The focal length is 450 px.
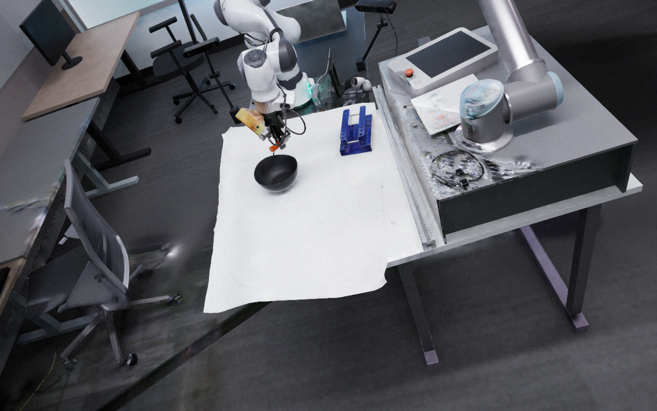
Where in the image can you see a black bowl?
(282,178)

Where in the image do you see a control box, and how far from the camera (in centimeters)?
[431, 59], 158.2 centimeters

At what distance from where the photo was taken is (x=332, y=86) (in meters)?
2.285

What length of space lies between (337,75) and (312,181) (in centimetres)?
77.4

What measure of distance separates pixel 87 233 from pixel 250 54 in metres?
1.364

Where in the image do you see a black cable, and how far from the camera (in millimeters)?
[462, 182], 1207 millimeters

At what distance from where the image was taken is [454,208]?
1288 millimetres

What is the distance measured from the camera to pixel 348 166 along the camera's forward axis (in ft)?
5.596

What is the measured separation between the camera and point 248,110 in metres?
1.446

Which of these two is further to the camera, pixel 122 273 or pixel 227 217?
pixel 122 273

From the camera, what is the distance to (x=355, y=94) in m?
2.170

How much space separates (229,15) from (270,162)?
1.793 ft

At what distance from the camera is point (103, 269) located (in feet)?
7.205

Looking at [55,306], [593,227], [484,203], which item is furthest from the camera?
[55,306]

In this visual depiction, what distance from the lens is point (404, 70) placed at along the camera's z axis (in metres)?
1.587

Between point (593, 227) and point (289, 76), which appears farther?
point (289, 76)

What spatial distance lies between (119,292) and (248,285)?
3.992 ft

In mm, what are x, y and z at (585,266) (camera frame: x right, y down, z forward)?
(944, 223, 1670)

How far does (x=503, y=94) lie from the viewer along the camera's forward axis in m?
1.187

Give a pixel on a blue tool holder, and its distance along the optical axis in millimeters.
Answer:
[360, 139], 1718 millimeters

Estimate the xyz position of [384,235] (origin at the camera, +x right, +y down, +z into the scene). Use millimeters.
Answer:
(175, 94, 1430)
